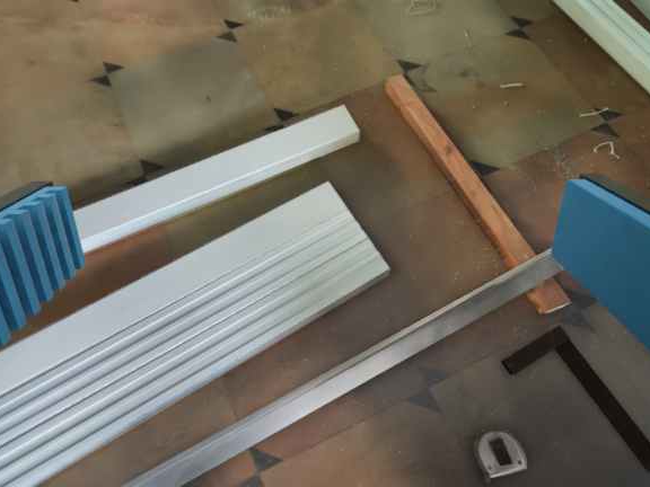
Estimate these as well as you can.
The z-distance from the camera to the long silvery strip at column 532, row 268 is 791 millimetres.
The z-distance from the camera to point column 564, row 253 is 86 millimetres.
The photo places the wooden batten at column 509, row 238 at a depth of 835 millimetres.
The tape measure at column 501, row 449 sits 698 millimetres from the camera.
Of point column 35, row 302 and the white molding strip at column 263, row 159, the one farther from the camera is the white molding strip at column 263, row 159.
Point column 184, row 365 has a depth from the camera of 745 millimetres.
